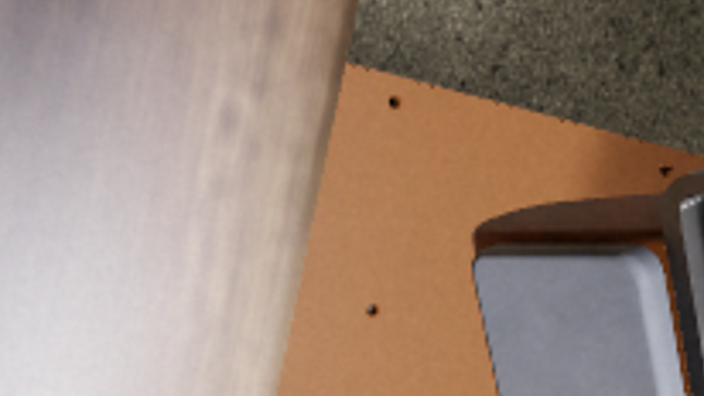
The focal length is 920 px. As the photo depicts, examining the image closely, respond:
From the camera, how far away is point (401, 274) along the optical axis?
80.6cm

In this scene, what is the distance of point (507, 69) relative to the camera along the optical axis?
1.197m

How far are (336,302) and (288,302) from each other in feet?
2.027

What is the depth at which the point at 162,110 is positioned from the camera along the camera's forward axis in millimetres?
155

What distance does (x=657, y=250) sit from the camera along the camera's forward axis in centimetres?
9.7

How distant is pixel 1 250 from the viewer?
0.145 m

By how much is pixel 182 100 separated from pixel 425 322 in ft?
2.239

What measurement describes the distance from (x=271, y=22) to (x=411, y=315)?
2.194 feet

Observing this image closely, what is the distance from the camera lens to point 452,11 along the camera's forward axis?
1.157 metres

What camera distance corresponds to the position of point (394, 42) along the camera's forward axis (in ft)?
3.701

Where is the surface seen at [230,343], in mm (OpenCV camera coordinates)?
(-22, 26, 164)

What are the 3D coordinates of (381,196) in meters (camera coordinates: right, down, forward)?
(0.022, 0.000, 0.791)

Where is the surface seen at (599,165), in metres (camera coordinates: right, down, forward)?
(0.219, -0.026, 0.882)

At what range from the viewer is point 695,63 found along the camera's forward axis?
4.323 ft

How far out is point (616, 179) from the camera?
89.2cm
